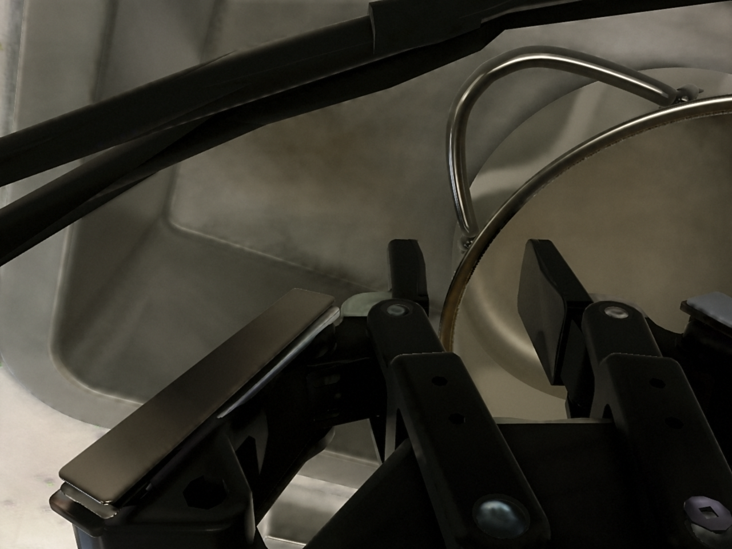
Estimate the distance from the camera to the spot at pixel (215, 230).
1) 37 cm
2) 22 cm
3) 13 cm
Answer: 2
Which is nearer in depth, the spot at pixel (284, 490) or the spot at pixel (57, 184)?
1) the spot at pixel (57, 184)
2) the spot at pixel (284, 490)
Answer: 1
What depth does the camera see the spot at pixel (362, 281) at?
1) 39 cm
2) 23 cm
3) 65 cm
Answer: 2
What is the true 3D distance from the spot at pixel (594, 408) to the spot at pixel (551, 393)?
1) 12 cm
2) 26 cm
Answer: 1
Estimate the real-world distance between the spot at pixel (57, 184) and the spot at pixel (362, 281).
1) 25 cm
2) 17 cm
Answer: 2
Report the depth value at the spot at pixel (594, 408).
1) 3 cm
2) 5 cm
3) 8 cm
4) 11 cm
Answer: 4
what's the real distance the spot at pixel (215, 230) to the spot at pixel (284, 490)
1) 5 cm
2) 3 cm
3) 9 cm
Answer: 3
Can you tell how far the spot at pixel (67, 330) is from the camera?
1) 8 cm
2) 16 cm
Answer: 2
